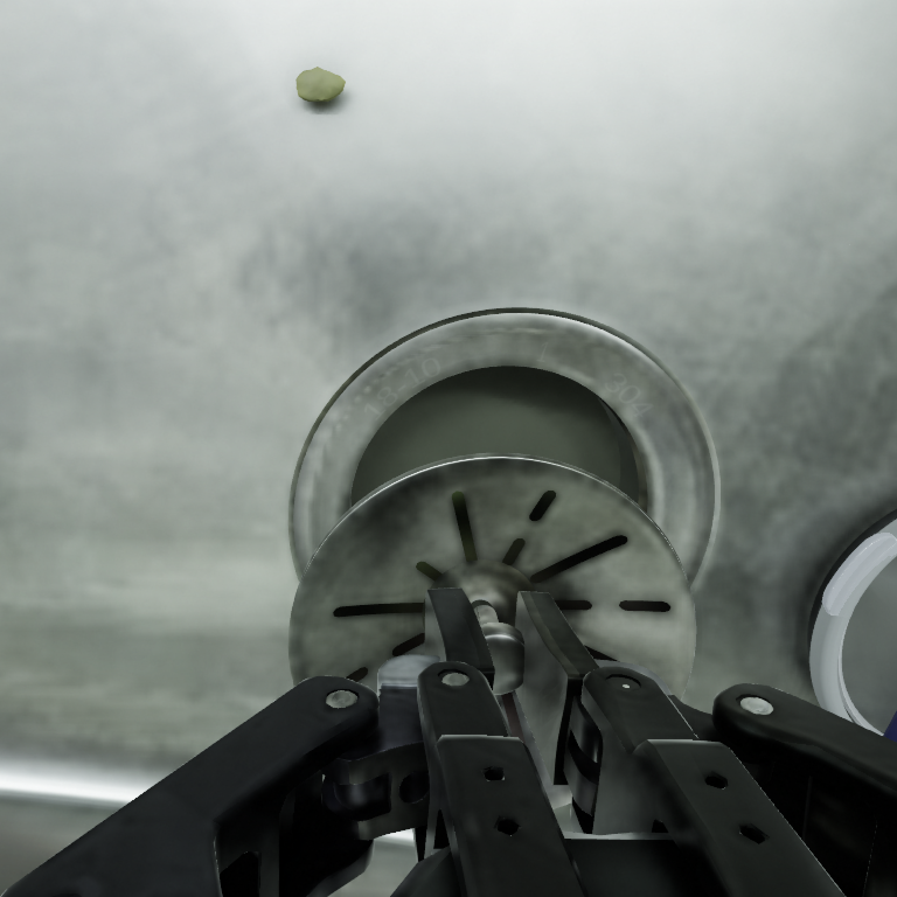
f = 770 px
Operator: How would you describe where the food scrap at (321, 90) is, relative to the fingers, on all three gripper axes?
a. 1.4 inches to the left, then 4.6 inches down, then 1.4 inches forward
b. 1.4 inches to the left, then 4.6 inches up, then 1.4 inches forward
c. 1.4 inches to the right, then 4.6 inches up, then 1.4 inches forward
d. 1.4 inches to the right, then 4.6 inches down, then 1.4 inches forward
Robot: b
